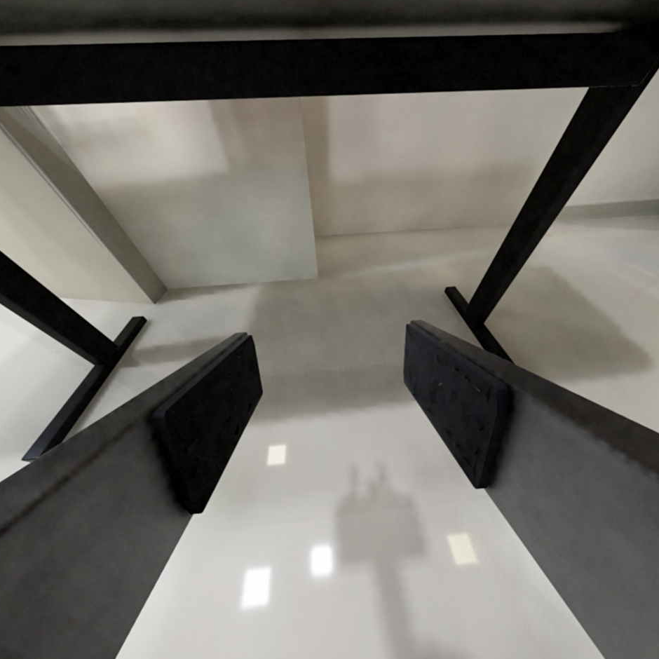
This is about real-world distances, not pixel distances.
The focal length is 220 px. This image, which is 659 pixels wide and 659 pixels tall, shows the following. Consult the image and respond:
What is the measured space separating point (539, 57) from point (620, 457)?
0.682 metres

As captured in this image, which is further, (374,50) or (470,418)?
(374,50)

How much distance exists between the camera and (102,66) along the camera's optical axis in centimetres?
38.1

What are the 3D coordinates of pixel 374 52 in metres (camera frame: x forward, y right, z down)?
(0.378, 0.077, -0.439)

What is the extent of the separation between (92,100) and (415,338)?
657 millimetres

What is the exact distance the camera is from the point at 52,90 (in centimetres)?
39.7

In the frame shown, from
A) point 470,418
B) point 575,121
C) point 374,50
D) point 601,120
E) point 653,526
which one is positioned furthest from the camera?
point 575,121

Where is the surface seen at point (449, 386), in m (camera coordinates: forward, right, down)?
(0.048, 0.028, 0.015)

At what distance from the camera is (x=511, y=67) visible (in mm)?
392

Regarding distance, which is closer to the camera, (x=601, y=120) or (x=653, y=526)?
(x=653, y=526)

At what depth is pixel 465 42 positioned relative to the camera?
0.372 m

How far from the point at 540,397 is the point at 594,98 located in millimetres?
848

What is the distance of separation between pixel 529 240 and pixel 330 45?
2.182 feet

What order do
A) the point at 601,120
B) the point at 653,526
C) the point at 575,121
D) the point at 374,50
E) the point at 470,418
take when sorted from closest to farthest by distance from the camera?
the point at 653,526, the point at 470,418, the point at 374,50, the point at 601,120, the point at 575,121

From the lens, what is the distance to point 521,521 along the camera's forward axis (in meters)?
0.032

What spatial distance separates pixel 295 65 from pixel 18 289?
34.89 inches

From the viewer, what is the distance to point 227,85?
0.398m

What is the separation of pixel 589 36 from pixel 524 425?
0.722m

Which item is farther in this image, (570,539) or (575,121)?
(575,121)

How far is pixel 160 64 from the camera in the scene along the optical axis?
38.1 centimetres

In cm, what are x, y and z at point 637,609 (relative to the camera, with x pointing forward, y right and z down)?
(1.8, 3.1, 2.9)

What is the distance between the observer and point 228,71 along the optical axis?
0.387m

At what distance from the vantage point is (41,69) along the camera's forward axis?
38.2 centimetres
